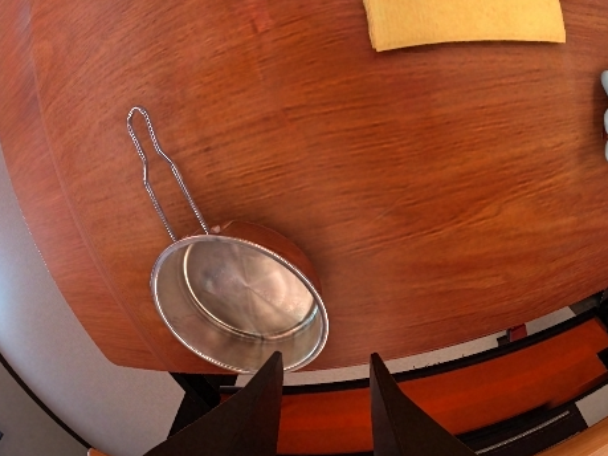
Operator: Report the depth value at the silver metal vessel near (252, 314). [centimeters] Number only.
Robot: 18.2
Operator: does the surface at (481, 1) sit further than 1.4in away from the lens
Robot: yep
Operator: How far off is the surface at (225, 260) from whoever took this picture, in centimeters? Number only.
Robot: 16.5
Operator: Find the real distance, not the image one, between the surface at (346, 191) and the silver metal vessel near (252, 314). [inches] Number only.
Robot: 3.9
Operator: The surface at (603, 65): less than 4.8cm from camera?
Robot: nope
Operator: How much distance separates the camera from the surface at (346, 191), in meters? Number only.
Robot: 0.140
